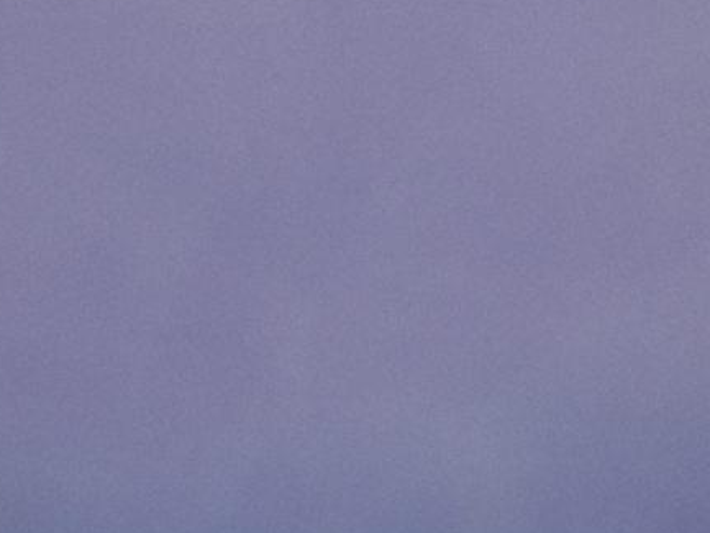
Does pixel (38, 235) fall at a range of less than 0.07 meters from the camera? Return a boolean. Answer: False
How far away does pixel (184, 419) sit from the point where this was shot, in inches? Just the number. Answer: 4.8
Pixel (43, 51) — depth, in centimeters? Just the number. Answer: 10.8
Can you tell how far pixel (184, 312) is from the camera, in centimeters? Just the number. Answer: 11.7
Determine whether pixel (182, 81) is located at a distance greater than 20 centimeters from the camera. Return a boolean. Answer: False
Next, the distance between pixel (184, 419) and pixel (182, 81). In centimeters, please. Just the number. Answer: 2.9
